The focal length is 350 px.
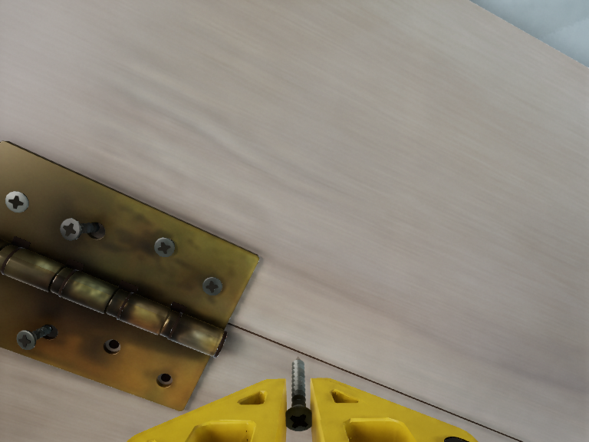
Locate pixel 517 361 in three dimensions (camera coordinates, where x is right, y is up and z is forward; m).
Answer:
(0.102, -0.064, 0.161)

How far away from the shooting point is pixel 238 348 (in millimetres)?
148

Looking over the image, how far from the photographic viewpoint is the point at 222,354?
14.8 cm

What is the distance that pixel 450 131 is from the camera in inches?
5.41

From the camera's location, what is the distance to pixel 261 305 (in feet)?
0.476

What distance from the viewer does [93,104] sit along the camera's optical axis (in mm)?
124

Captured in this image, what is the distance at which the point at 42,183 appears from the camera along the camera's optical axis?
0.126 metres

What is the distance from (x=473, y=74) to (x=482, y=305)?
9.6 cm

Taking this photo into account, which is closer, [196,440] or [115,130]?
[196,440]

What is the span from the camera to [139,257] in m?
0.135

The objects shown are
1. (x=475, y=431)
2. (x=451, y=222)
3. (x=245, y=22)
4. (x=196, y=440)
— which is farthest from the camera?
(x=475, y=431)

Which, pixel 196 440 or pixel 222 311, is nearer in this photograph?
pixel 196 440

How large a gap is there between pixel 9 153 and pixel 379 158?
134 millimetres

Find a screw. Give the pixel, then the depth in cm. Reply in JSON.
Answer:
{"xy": [297, 418], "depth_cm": 8.5}

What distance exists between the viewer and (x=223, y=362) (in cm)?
14.9

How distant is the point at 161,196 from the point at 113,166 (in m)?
0.020

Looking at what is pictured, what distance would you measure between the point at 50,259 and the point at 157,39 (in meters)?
0.088

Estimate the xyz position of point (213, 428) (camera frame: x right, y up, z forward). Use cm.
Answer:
(-1.5, -3.9, 6.6)
